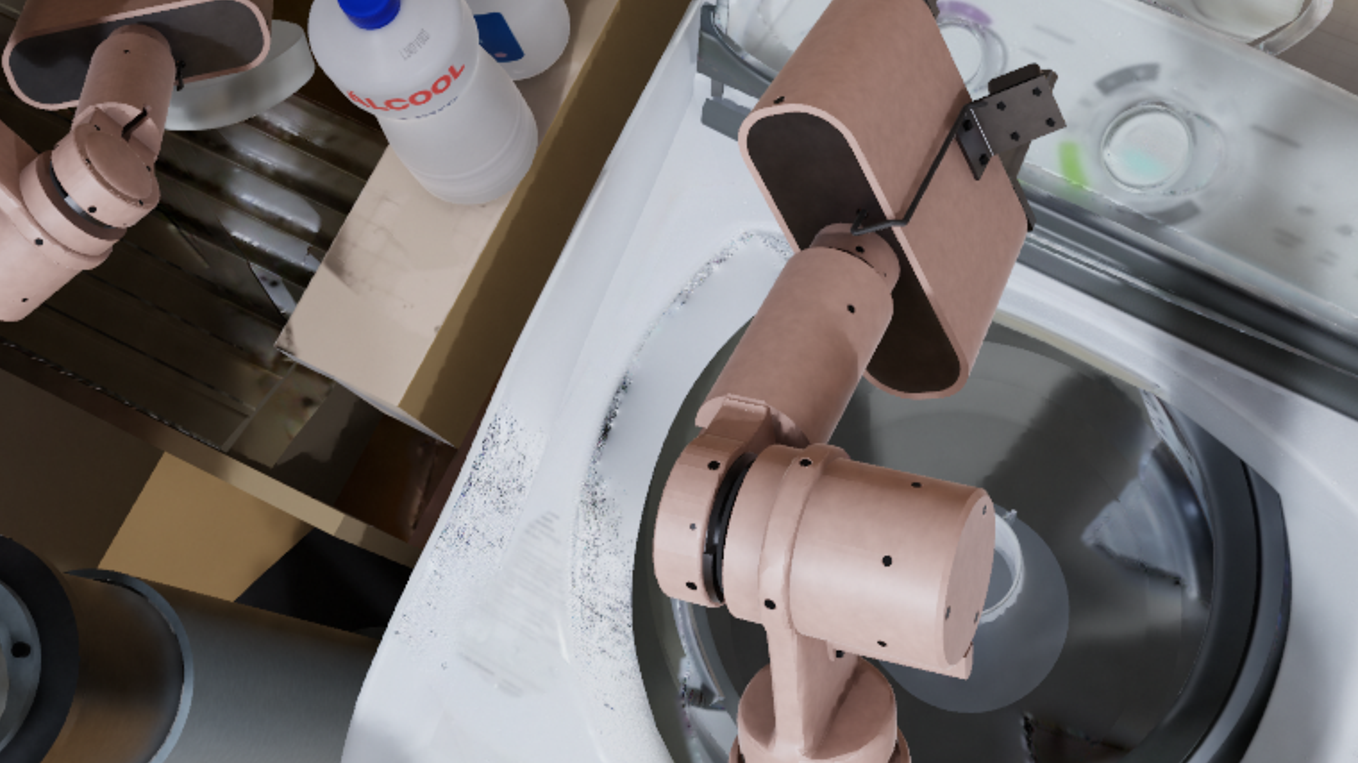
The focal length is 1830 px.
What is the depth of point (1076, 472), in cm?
170.7
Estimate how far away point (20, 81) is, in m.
1.08
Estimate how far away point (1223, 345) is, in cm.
117.5
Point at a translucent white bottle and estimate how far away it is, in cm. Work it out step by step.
Position in the image: (476, 106)
Edges: (371, 114), (478, 42)
Size in the image = sqrt((478 - 371)^2 + (114 - 42)^2) = 129 px
Actual size: about 7.4 cm
Distance = focal length * actual size / size in the image = 1830 * 7.4 / 129 = 105.0 cm
